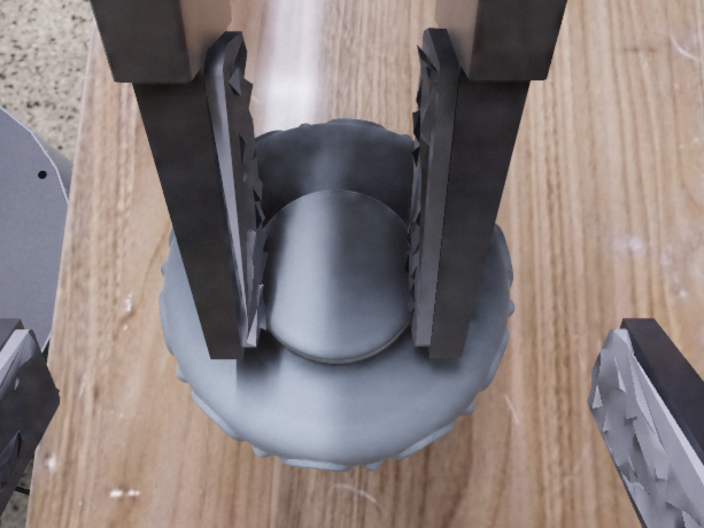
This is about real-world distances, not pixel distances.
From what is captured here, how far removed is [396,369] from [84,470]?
0.736ft

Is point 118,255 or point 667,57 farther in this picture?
point 667,57

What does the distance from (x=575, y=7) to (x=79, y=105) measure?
3.785ft

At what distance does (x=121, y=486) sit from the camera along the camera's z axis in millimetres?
261

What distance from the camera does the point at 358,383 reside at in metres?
0.092

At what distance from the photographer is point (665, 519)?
68mm

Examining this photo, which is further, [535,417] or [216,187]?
[535,417]

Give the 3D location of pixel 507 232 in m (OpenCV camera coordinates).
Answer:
(0.075, -0.015, 0.285)

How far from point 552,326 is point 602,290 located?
0.097 feet

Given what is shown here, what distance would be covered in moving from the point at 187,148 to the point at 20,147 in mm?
909

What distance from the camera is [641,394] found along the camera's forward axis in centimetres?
7.4

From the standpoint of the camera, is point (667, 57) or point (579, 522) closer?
point (579, 522)

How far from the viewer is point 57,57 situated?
1.237m

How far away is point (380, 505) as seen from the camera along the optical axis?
261 mm

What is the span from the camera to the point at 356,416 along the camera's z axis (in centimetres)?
9.2

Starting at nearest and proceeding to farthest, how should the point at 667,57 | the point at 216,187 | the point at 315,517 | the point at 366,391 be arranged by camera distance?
the point at 216,187 < the point at 366,391 < the point at 315,517 < the point at 667,57

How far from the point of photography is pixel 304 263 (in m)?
0.087

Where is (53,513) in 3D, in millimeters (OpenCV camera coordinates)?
(-132, 110, 259)

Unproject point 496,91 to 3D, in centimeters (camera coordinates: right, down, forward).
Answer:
(1.5, -1.8, 6.0)

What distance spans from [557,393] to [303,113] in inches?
7.12

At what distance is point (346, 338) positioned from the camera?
0.278 ft

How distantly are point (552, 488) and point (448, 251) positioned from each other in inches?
9.08

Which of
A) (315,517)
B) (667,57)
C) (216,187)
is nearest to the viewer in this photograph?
(216,187)
